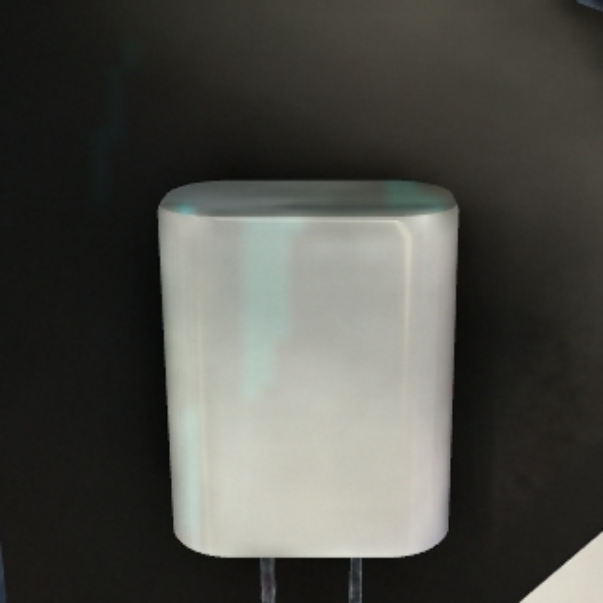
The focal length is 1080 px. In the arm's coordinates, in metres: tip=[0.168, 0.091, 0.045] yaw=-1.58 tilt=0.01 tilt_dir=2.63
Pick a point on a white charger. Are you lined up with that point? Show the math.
White charger: at (313, 358)
Going straight down, the gripper lands at: (322, 389)
Error right in the image ≈ -0.002 m
Error up in the image ≈ 0.005 m
Image right, in the arm's axes = (cos(yaw), sin(yaw)) = (cos(-1.58), sin(-1.58)) = (-0.009, -1.000)
Image up, in the arm's axes = (-sin(yaw), cos(yaw)) = (1.000, -0.009)
Move = error right × image right + error up × image up = -0.002 × (-0.009, -1.000) + 0.005 × (1.000, -0.009) = (0.005, 0.002) m
Goal = tip + move = (0.168, 0.091) + (0.005, 0.002) = (0.173, 0.093) m
Distance to move = √(0.005² + 0.002²) = 0.005 m
Lined up (within 0.02 m)? 0.005 < 0.02, so yes
